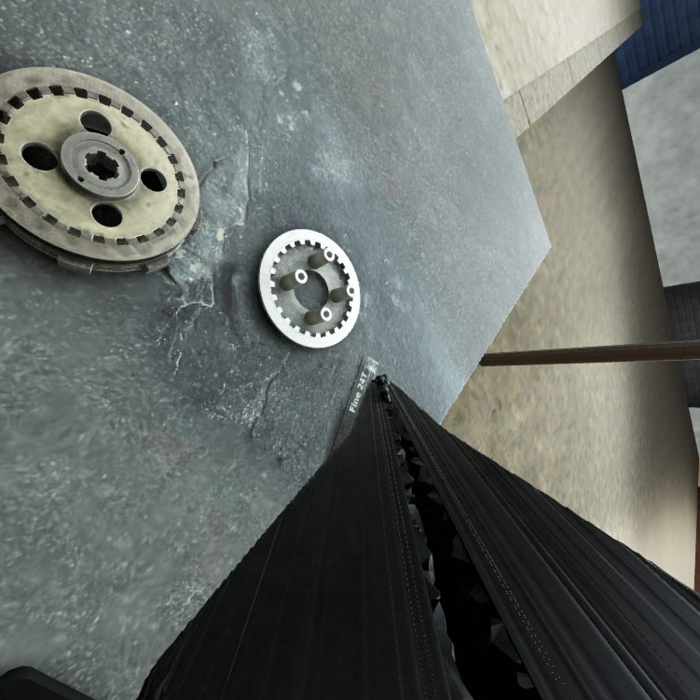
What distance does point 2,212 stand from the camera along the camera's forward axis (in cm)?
17.7

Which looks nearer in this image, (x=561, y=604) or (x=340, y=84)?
(x=561, y=604)

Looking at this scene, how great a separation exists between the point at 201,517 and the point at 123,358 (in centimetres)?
12.8

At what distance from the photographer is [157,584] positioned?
0.730ft

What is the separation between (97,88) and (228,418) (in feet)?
0.74

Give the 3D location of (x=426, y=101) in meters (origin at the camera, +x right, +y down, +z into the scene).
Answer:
(0.105, -0.343, 0.461)

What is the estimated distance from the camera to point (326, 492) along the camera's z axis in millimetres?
40

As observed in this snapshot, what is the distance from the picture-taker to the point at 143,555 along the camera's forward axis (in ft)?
0.72

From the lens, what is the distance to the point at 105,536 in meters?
0.21

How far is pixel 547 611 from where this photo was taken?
2.5 centimetres

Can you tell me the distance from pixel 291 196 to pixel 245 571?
1.084ft

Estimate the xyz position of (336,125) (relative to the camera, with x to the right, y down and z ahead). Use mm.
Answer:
(-14, -238, 354)

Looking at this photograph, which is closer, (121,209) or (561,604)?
(561,604)

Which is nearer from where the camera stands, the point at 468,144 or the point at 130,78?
the point at 130,78

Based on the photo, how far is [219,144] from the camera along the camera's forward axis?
0.892 ft

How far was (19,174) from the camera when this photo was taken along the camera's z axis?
0.17 m

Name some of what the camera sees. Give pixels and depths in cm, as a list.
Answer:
- clutch hub [56, 130]: 18.7 cm
- silver pressure plate [308, 324]: 30.7 cm
- round metal clutch component [53, 77]: 18.7 cm

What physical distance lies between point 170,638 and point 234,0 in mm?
506
